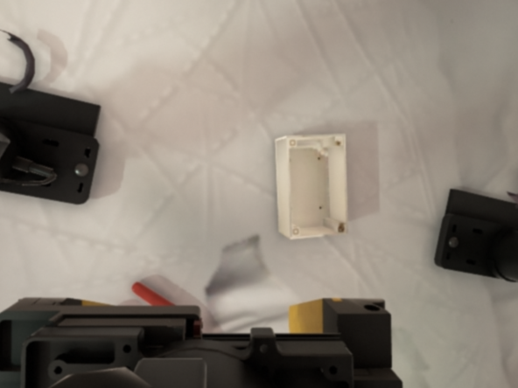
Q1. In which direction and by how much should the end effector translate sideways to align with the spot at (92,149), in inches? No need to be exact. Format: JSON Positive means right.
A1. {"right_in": -5}

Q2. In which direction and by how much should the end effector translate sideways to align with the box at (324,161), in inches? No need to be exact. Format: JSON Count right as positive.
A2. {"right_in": 5}

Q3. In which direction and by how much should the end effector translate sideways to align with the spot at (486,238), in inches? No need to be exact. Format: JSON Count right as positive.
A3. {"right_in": 14}

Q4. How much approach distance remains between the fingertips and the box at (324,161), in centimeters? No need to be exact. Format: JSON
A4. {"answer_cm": 20}

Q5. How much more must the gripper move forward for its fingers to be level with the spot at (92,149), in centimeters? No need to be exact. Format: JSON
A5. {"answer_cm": 13}

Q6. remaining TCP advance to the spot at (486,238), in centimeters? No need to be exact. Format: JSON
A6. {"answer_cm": 23}

